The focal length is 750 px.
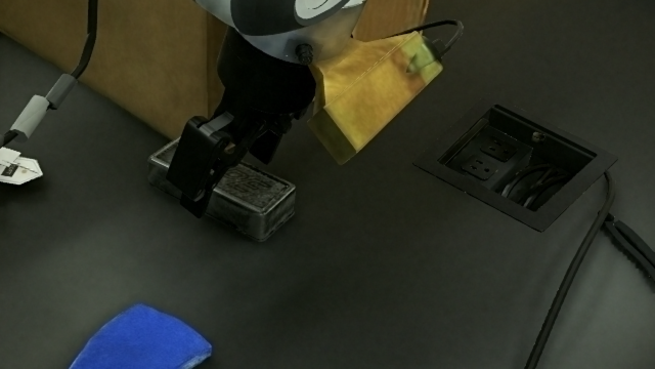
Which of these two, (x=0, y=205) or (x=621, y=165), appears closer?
(x=0, y=205)

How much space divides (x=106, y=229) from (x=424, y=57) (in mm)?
291

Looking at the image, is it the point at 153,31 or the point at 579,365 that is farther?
the point at 153,31

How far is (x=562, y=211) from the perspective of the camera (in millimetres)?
682

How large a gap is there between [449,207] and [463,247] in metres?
0.052

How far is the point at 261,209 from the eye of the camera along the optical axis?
60.5 cm

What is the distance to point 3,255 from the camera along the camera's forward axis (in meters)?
0.582

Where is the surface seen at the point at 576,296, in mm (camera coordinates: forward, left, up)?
(600, -200, -90)

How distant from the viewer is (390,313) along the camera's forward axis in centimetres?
56.9

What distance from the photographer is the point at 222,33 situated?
2.058 ft

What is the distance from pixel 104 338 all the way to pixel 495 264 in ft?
1.031

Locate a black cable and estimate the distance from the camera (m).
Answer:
[538,351], 0.528 m

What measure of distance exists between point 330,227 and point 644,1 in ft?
2.319

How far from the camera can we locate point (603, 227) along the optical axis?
67.3cm

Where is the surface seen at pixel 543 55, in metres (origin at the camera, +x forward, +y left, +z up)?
(0.925, -0.267, 0.159)

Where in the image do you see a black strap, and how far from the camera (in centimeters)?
(610, 223), 66.9 centimeters

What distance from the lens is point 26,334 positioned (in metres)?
0.524

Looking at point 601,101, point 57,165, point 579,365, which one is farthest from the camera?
point 601,101

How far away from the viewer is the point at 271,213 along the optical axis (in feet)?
1.997
